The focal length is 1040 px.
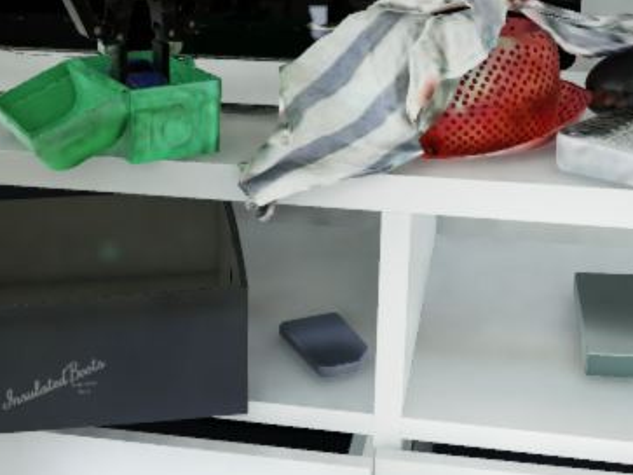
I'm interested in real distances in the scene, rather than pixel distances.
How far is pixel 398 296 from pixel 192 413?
0.622 feet

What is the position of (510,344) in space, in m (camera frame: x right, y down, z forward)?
(0.179, 0.099, 0.977)

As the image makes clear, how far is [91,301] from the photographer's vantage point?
77.9cm

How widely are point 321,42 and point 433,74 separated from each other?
104 millimetres

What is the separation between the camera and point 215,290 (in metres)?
0.797

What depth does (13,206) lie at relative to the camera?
101.9 centimetres

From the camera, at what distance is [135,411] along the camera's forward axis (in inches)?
32.46

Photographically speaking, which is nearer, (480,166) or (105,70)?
(480,166)

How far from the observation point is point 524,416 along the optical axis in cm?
85.4

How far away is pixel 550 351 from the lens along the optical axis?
37.98 inches

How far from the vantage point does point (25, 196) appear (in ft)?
3.336

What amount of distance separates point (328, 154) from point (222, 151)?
0.323ft

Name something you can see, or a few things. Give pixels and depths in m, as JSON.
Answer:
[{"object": "striped cloth", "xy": [321, 140], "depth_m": 0.800}]

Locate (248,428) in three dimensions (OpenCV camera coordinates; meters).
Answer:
(-0.085, 0.236, 1.296)

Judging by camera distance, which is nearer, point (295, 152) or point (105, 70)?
point (295, 152)

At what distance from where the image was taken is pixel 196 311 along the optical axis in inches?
31.56

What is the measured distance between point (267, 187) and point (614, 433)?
0.338m
